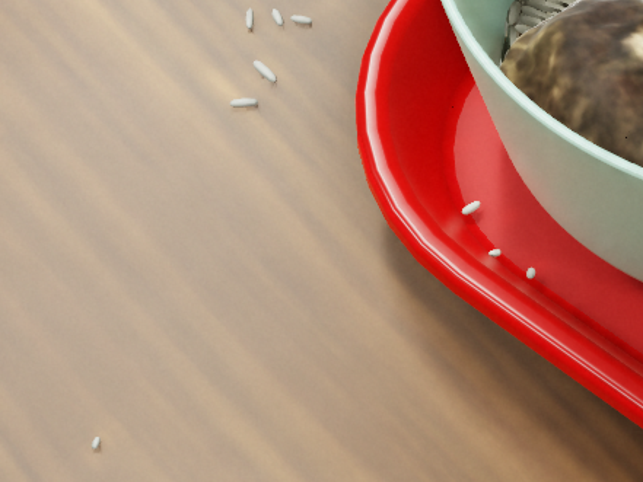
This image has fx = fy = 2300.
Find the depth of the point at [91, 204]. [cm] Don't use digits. forty centimetres
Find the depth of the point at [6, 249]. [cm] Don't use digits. thirty-nine centimetres
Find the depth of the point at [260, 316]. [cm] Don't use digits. thirty-eight centimetres
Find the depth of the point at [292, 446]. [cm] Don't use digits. thirty-seven centimetres
